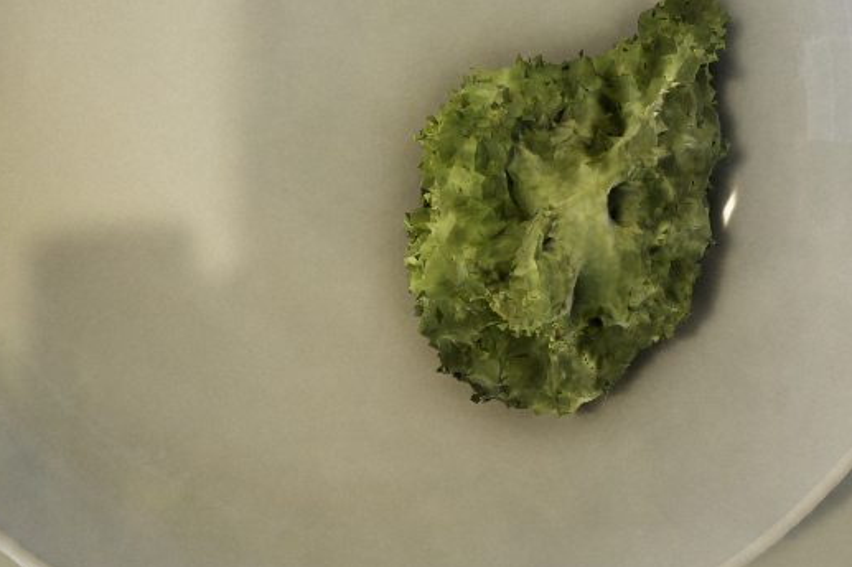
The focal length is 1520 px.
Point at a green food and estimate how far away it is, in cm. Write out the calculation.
Pixel: (567, 257)
Opposite edges: (536, 415), (583, 52)
Size in the image = √((583 − 536)² + (415 − 52)²) = 366 px
Actual size ≈ 6.1 cm
Distance = focal length × actual size / size in the image = 1520 × 6.1 / 366 = 25.3 cm
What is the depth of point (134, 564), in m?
0.240
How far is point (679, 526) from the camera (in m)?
0.254
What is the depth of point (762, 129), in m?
0.262
